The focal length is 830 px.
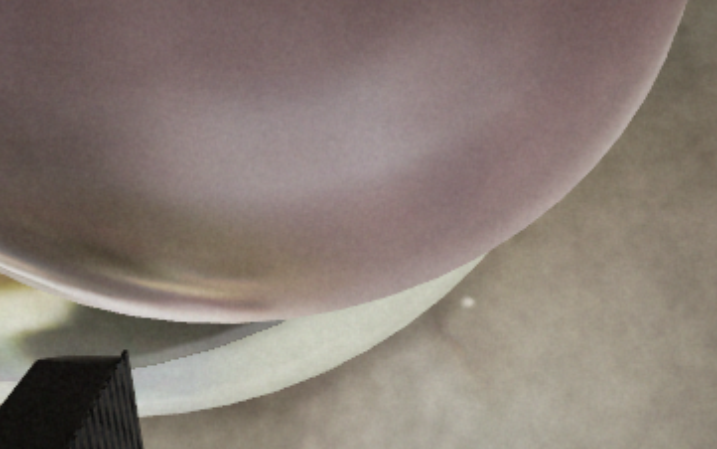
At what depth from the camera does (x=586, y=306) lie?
0.25 m

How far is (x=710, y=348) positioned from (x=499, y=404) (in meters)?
0.07

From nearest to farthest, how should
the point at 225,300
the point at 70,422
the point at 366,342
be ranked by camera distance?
the point at 70,422 < the point at 225,300 < the point at 366,342

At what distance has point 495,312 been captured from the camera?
249mm

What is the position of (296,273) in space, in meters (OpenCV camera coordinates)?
(-0.009, 0.007, 0.130)

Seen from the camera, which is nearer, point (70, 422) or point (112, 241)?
point (70, 422)

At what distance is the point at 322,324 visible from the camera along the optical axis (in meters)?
0.20

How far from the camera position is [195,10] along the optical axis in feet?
0.34

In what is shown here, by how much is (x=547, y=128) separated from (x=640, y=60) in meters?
0.02

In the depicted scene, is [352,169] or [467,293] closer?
[352,169]

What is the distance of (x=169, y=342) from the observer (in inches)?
7.09

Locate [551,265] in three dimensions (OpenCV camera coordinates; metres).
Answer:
(0.059, 0.013, 0.251)

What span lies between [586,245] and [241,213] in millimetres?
161

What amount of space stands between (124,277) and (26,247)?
0.047 ft

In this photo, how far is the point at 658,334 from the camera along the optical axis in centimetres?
24.4

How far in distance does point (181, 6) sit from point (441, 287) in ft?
0.47

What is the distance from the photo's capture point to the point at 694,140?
0.26m

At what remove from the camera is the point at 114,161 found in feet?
0.36

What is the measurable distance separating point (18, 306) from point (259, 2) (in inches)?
4.17

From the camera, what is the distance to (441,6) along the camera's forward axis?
10.6 cm

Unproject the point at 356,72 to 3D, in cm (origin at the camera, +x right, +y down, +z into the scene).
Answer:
(0.0, -2.0, 10.7)

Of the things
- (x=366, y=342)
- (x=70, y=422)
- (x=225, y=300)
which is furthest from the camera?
(x=366, y=342)

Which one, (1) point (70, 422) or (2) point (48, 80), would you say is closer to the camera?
(1) point (70, 422)
